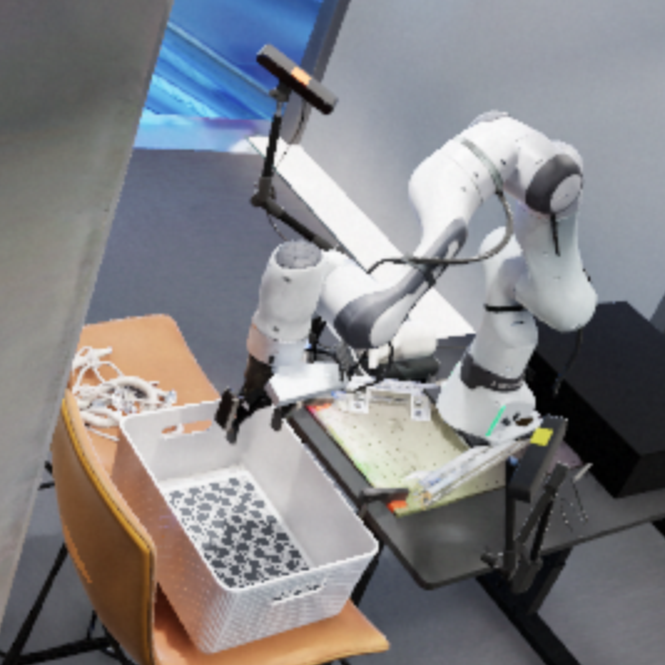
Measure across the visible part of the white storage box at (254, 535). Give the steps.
Real span: about 40.7 cm
Edge pixels: (194, 404), (297, 627)
Span in pixels = sqrt((297 - 194)^2 + (627 - 404)^2) = 246 px
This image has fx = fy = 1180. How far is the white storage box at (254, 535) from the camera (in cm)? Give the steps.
Depth = focal length * real span / span in pixels = 1180 * 40.7 / 246 = 195.2 cm
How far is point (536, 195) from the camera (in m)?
1.863
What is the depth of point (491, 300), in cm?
221.0
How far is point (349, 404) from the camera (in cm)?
231.7
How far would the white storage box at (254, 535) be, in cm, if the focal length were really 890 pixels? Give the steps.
Depth = focal length * real span / span in pixels = 890 * 40.7 / 246 = 147.2 cm
